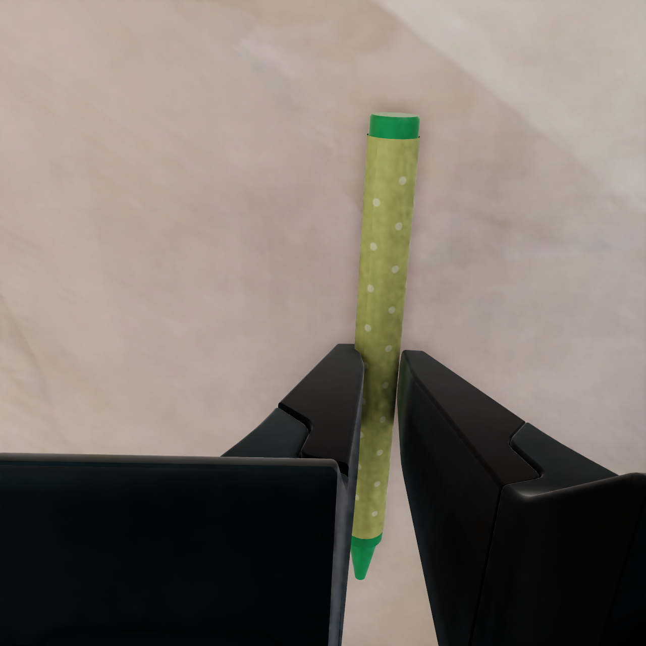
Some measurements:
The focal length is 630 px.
Operator: From this vantage point, how far off is the surface at (394,180)? (in cm) Number only.
Robot: 9.4
Operator: The surface at (459,167) vs the surface at (547,588): is the first one nearer the camera? Return a boolean.
Robot: false
Operator: what is distance of the yellow-green crayon near (392,229) to the camera
(in cm) Number only.
Robot: 9.7
